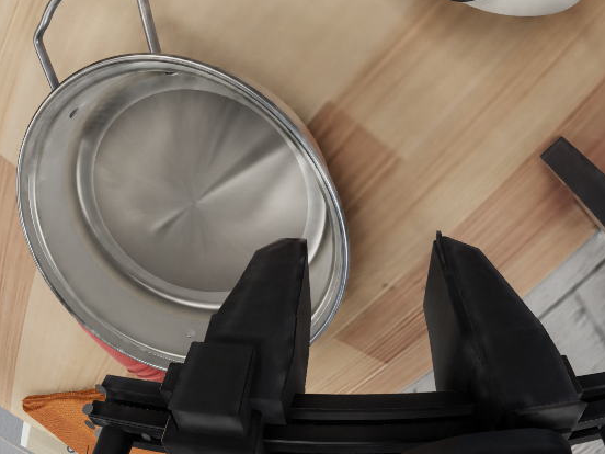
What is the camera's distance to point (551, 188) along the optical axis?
124mm

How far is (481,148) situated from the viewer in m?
0.118

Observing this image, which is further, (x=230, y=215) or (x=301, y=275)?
(x=230, y=215)

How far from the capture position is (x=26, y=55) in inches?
4.28

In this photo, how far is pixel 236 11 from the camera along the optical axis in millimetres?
102

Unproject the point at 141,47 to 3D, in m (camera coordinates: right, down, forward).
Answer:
(-0.048, -0.052, 0.108)

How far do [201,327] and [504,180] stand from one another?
119mm

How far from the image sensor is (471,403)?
0.198 ft

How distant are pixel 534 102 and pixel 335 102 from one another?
62 millimetres

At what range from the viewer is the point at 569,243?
0.443ft

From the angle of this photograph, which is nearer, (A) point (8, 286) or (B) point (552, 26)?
(B) point (552, 26)

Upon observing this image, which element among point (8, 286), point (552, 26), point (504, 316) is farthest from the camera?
point (8, 286)

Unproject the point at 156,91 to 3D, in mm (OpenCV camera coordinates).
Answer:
(-44, -40, 113)

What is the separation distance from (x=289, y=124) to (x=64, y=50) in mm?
84

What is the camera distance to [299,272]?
83 millimetres

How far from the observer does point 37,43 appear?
84mm

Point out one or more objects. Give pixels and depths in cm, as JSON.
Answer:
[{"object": "round metal container", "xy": [124, 184], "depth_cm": 13.0}]

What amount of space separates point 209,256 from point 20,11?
0.109m
